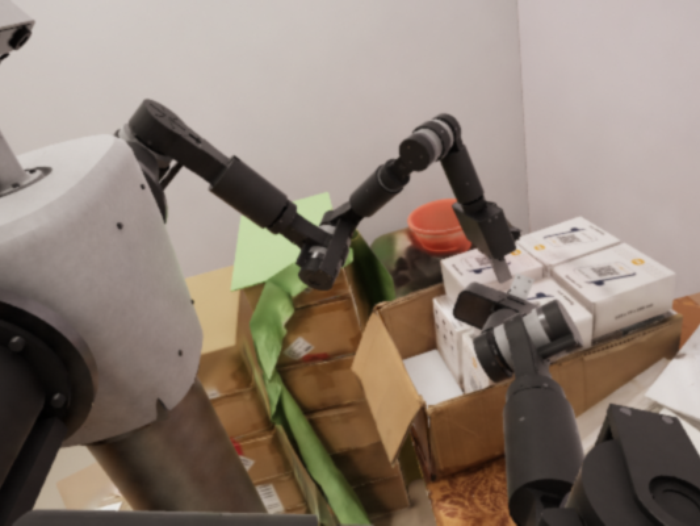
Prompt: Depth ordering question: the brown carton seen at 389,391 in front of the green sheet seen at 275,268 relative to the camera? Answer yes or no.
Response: Yes

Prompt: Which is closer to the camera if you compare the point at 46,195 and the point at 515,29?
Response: The point at 46,195

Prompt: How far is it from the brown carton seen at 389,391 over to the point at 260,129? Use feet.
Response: 4.1 feet

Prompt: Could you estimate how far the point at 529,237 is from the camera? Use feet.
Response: 3.5 feet

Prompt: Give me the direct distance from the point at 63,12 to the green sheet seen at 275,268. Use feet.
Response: 3.7 feet

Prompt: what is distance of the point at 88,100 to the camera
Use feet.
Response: 5.8 feet

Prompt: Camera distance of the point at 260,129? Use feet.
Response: 6.2 feet

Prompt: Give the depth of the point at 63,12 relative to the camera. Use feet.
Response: 5.3 feet

